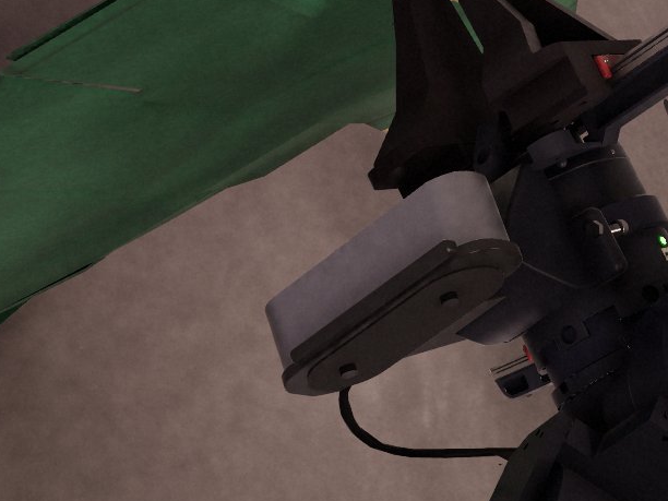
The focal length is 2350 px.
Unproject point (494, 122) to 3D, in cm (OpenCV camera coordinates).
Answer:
(5.2, -4.1, 75.8)

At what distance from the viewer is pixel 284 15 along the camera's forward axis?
85.9 cm

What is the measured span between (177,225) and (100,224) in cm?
20.3

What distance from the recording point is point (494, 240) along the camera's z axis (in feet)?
2.23

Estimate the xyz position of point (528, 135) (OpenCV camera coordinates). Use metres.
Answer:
(0.062, -0.036, 0.744)

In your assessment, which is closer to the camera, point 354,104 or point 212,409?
point 354,104

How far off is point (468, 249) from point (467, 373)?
62.1 cm

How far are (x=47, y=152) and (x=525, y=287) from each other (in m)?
0.27

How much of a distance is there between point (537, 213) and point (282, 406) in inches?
21.27

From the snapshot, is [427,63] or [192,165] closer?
[427,63]

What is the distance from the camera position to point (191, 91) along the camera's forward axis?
0.91m

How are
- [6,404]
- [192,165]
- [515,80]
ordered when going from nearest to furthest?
[515,80] < [192,165] < [6,404]

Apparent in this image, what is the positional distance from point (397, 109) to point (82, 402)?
471mm

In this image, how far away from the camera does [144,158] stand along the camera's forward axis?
98.1cm

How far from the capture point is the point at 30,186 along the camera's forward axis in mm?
955

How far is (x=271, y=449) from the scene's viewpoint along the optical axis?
1238mm

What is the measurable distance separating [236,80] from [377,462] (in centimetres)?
38.5

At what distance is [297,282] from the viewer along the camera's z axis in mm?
723

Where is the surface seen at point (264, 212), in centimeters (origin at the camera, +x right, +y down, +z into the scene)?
(-3.8, -2.1, 128.0)

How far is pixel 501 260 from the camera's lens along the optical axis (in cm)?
68.7

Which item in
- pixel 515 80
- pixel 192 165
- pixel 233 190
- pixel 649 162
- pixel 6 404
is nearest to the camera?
pixel 515 80

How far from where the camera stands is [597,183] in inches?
29.10
